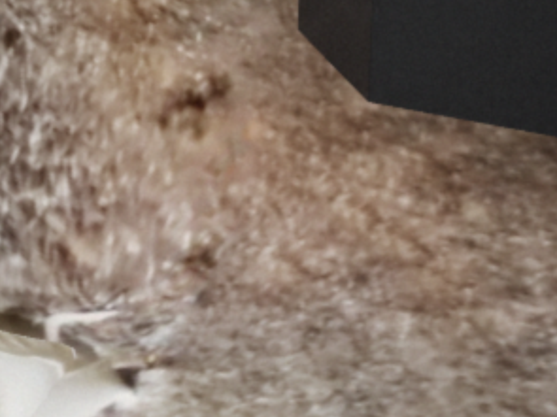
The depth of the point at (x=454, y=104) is 7.1 ft.
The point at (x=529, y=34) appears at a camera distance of 7.0 ft.
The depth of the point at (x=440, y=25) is 7.0 ft.
